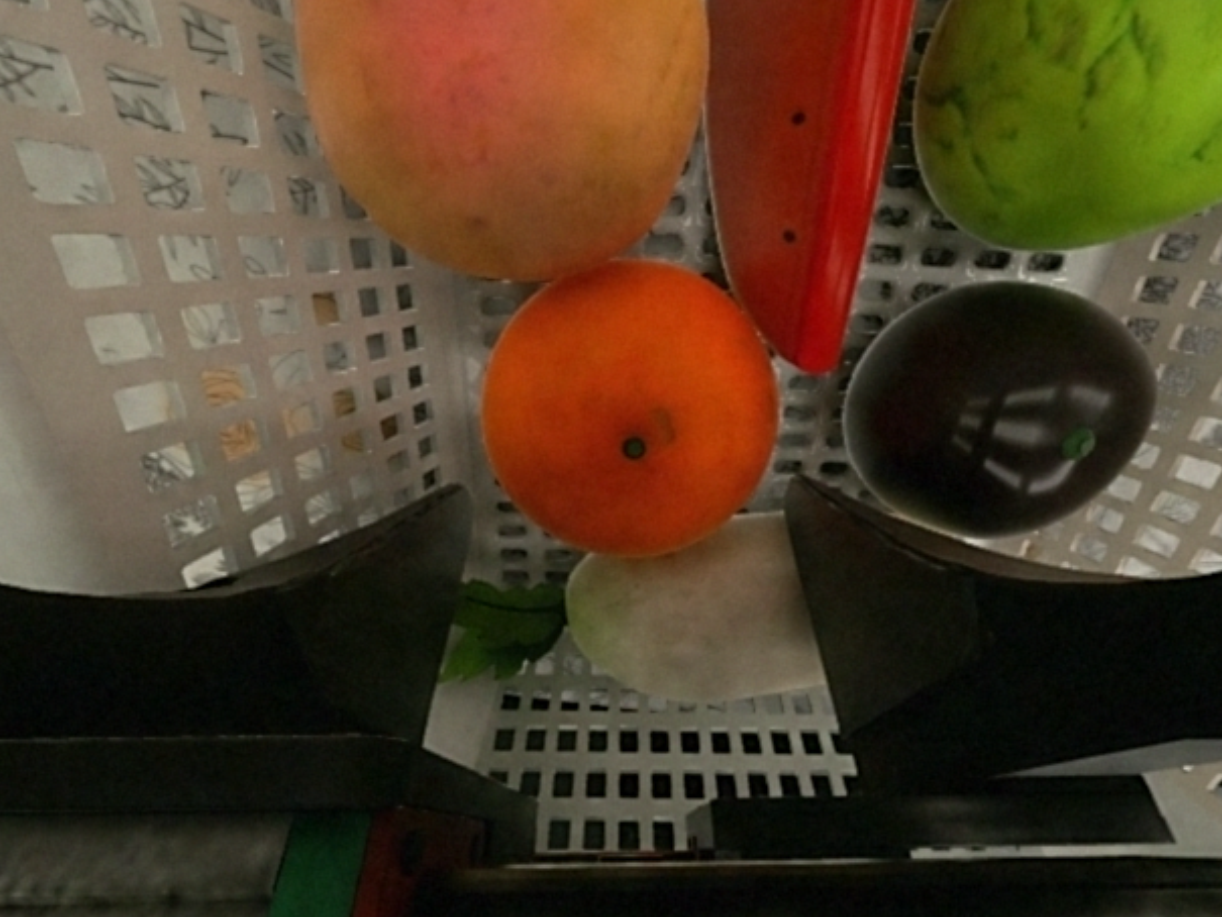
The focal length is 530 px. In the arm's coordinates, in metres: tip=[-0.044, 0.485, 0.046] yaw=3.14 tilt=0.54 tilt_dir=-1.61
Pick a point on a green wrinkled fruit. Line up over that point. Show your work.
Green wrinkled fruit: pixel (1057, 95)
Spot straight below the gripper: (625, 432)
Error right in the image ≈ 0.076 m
Error up in the image ≈ 0.077 m
Image right, in the arm's axes = (cos(yaw), sin(yaw)) = (cos(3.14), sin(3.14)) = (-1.000, 0.002)
Image up, in the arm's axes = (-sin(yaw), cos(yaw)) = (-0.002, -1.000)
Move = error right · image right + error up · image up = 0.076 · (-1.000, 0.002) + 0.077 · (-0.002, -1.000) = (-0.076, -0.077) m
Goal = tip + move = (-0.044, 0.485) + (-0.076, -0.077) = (-0.120, 0.408) m
Distance to move = √((-0.076)² + (-0.077)²) = 0.108 m
Lined up already (within 0.02 m)? 0.108 ≥ 0.02, so no
